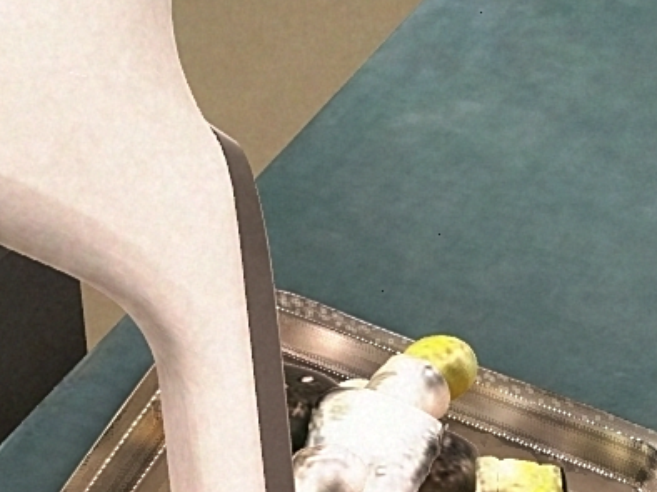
Operator: distance camera the surface at <175, 199>
Use metres.
Robot: Its depth is about 1.4 metres.
Operator: Camera distance of the surface at <486, 391>? Use metres.
Robot: 1.9 metres.
Operator: What is the distance between the camera and the surface at <27, 341>? Use metres.
Robot: The camera is 2.0 metres from the surface at <27, 341>.
Operator: If I'm looking through this camera, how far away is the surface at <222, 316>? Use metres.
Robot: It's about 1.4 metres away.
Operator: Depth of the surface at <336, 379> from the viewer? Use metres.
Robot: 1.9 metres from the camera.
Operator: What is the depth value of the surface at <100, 25>? Use metres.
Robot: 1.3 metres or so.
Operator: Distance, the surface at <175, 199> to the surface at <336, 379>? Use metres.
Robot: Around 0.6 metres, point to point.
